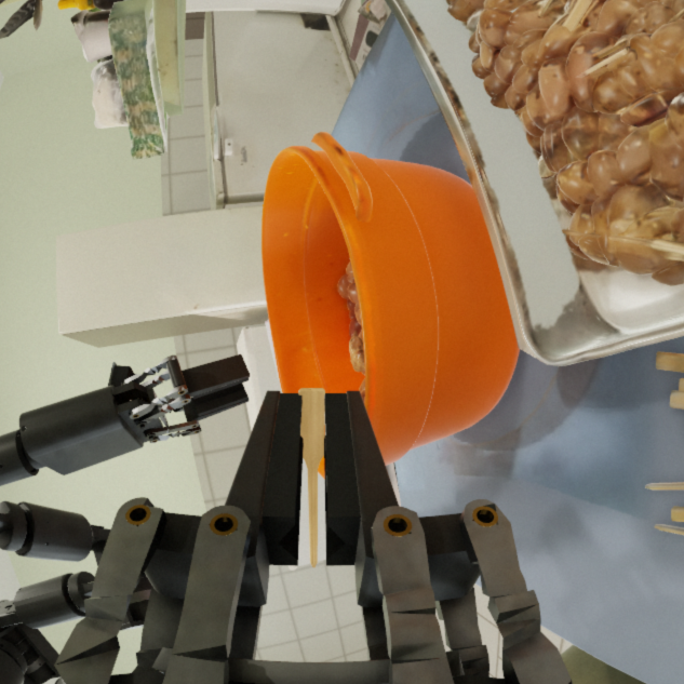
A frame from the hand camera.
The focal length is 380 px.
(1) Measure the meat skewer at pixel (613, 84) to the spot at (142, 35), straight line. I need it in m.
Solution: 0.40 meters
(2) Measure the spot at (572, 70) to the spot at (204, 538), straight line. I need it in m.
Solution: 0.25 meters
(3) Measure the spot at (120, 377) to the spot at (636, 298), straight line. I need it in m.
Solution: 0.41 meters
